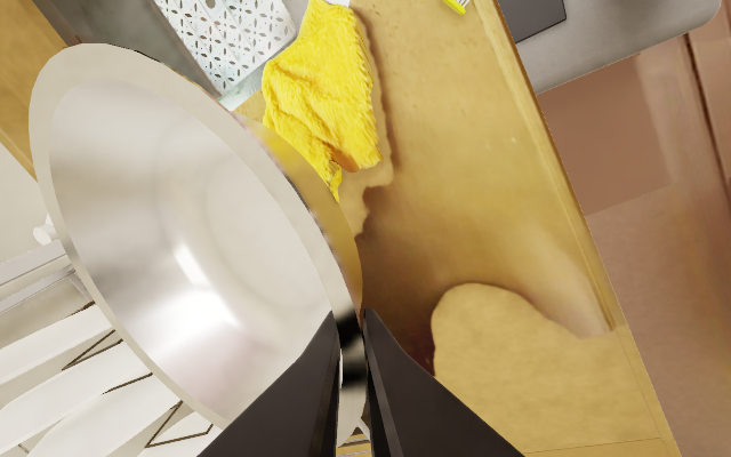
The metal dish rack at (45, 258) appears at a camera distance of 8.2in.
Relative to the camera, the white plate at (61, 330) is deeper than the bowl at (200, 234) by 2.1in.
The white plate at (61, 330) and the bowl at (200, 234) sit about 6.3in from each other.
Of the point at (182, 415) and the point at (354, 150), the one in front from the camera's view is the point at (354, 150).
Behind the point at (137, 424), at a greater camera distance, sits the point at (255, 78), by 6.3in.
